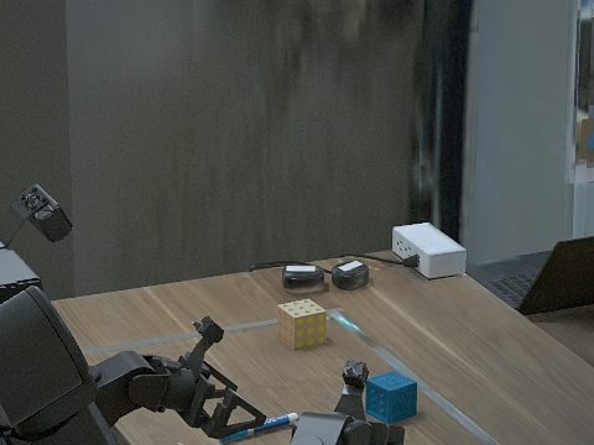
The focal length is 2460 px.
<question>When you look at this picture and think about how far things are from the camera, which would you say is nearer, the point at (267, 438) or the white power strip at (452, 263)? Reply in plain English.</question>
<answer>The point at (267, 438) is closest.</answer>
<question>Tell me the distance from the viewpoint to the blue block at (394, 387). Reply in plain English.</question>
<answer>I'd say 3.54 m.</answer>
<question>The white power strip at (452, 263) is how far from the patterned cube at (295, 333)? Reply in plain English.</question>
<answer>I'd say 0.40 m.</answer>
<question>Compute the depth of the black rounded box at (306, 282) in camera coordinates. Reply in plain English.</question>
<answer>About 4.00 m from the camera.</answer>
<question>The point at (380, 298): more than 2 m from the lens or not?</question>
<answer>Yes</answer>
<question>Less than 9 m from the camera: is that where the point at (552, 343) is?</question>
<answer>Yes</answer>
